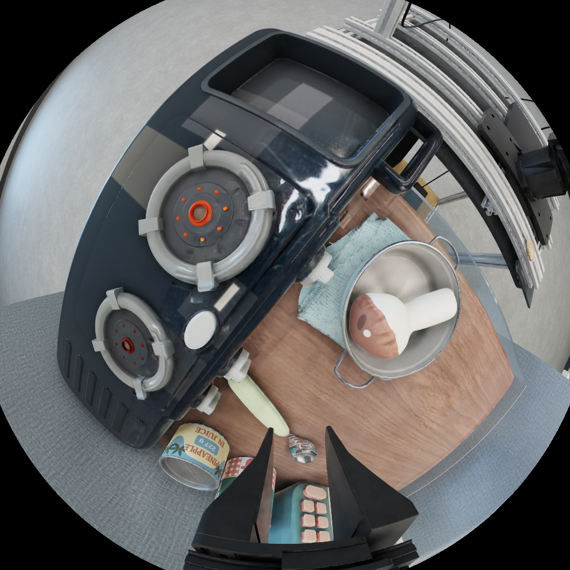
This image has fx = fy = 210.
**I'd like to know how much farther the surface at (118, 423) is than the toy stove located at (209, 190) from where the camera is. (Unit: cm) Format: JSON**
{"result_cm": 3.8}

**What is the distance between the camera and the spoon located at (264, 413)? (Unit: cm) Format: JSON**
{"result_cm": 16.7}

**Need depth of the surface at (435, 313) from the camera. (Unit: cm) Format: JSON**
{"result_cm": 11.5}

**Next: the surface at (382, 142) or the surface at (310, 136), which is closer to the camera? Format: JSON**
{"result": "surface at (382, 142)"}

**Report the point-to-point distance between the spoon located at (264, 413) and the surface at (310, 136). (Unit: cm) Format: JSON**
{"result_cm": 23.3}

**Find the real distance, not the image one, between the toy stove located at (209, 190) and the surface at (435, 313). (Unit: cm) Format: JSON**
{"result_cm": 16.0}

